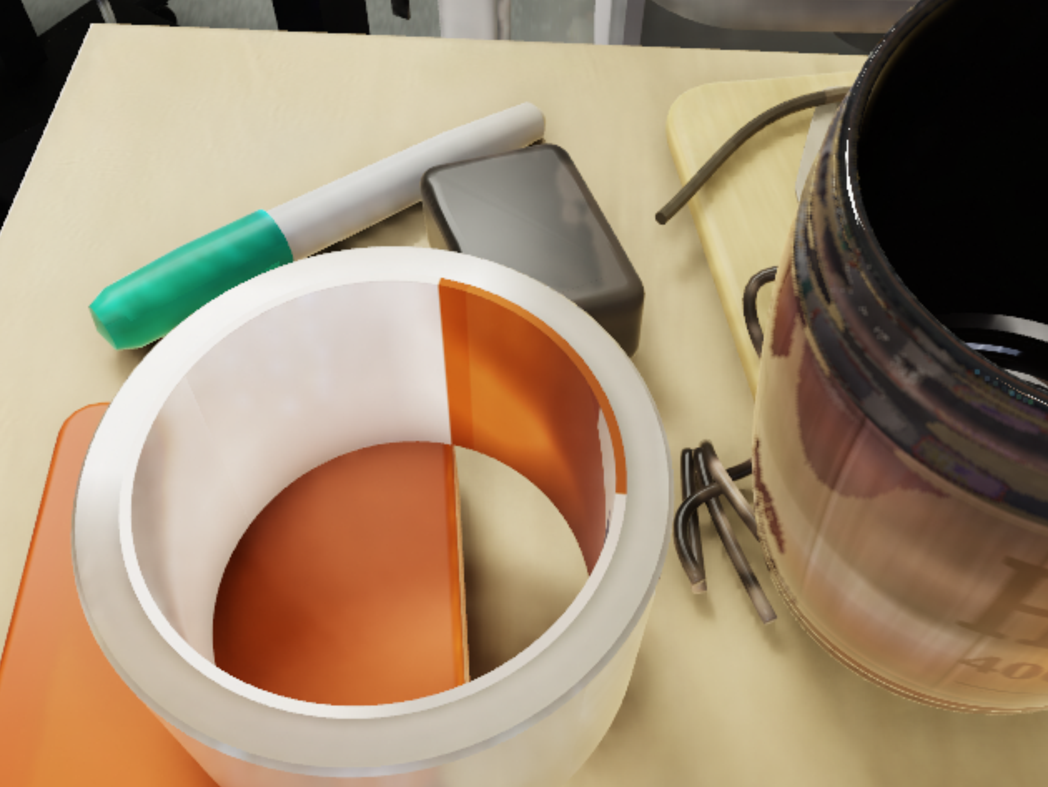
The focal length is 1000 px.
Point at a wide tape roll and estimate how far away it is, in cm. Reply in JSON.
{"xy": [483, 385], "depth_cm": 19.2}
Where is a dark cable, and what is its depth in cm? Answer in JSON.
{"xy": [802, 105], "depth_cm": 29.0}
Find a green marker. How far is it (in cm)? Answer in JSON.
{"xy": [343, 218], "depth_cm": 27.1}
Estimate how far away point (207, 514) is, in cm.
18.5
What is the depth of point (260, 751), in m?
0.131
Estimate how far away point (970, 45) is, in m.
0.152
